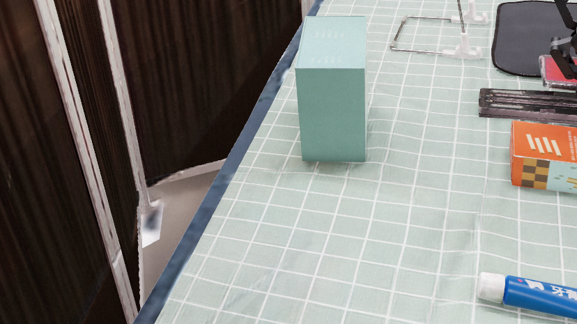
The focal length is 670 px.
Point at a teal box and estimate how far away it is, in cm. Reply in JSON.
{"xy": [339, 114], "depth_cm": 94.6}
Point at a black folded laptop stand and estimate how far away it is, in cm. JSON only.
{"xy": [552, 111], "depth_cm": 101.5}
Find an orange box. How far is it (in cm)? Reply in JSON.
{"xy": [545, 164], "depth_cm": 87.6}
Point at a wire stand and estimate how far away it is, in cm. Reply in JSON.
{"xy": [464, 51], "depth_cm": 119.1}
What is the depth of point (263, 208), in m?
0.927
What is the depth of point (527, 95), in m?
1.050
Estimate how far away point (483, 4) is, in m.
1.368
